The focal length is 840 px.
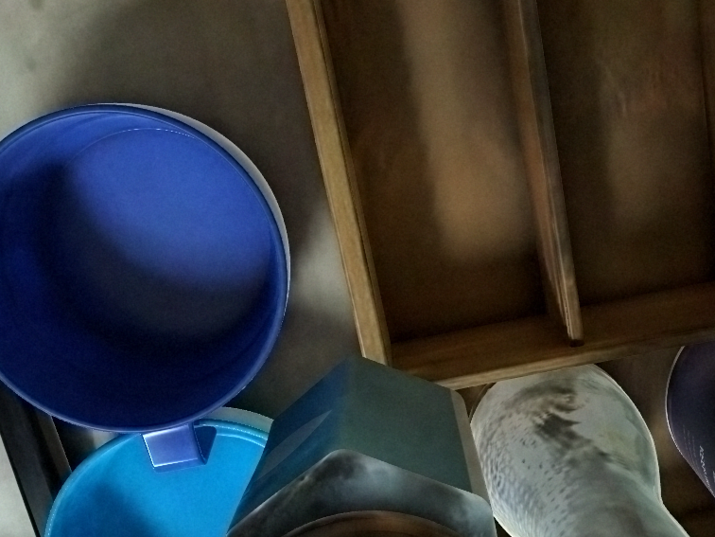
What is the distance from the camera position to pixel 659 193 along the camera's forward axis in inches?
11.68

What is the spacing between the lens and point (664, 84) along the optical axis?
0.287 meters

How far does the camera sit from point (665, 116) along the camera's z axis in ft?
0.952

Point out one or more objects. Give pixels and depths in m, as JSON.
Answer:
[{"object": "dark blue bowl", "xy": [142, 271], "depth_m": 0.314}]

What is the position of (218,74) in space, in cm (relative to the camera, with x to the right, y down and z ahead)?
(-4.9, -6.9, 29.8)

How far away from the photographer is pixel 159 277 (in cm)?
31.5

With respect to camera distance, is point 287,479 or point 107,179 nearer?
point 287,479

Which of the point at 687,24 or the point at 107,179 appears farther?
the point at 107,179

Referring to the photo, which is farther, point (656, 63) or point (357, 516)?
point (656, 63)

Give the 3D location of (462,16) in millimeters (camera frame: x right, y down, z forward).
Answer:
(35, -85, 283)

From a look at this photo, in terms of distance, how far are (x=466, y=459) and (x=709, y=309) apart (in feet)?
0.507

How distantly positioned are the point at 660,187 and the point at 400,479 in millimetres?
195

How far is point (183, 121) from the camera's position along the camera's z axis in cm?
25.4

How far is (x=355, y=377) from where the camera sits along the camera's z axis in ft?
0.593

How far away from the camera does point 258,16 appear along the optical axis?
0.963 ft

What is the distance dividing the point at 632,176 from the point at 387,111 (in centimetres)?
9.0

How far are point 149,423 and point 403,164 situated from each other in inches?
4.88

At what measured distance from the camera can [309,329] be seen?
321 millimetres
